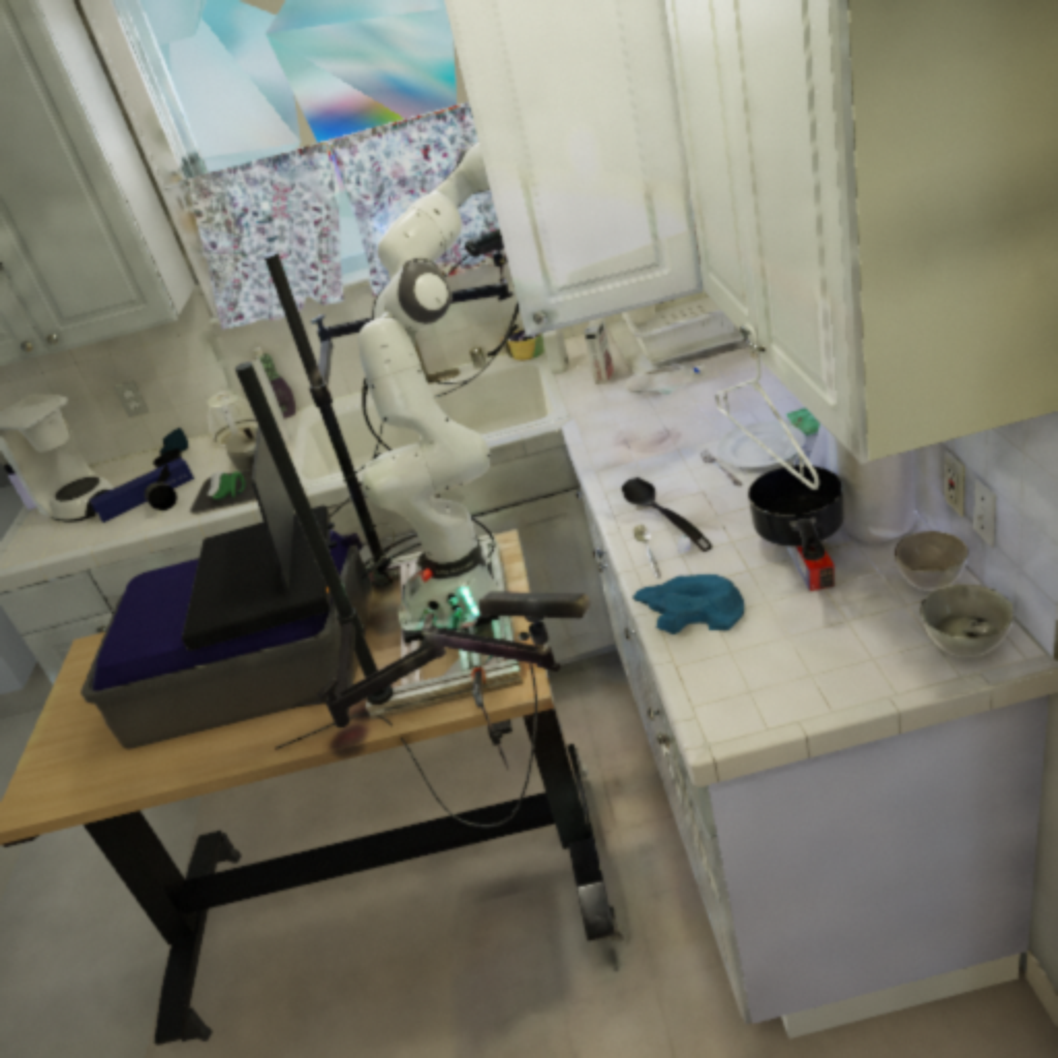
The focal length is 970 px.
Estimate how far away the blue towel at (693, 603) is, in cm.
194.0
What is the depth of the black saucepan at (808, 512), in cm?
187.7
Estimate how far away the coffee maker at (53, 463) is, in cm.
286.7
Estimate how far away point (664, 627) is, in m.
1.87
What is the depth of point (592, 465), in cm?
248.5
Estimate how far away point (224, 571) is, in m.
2.03
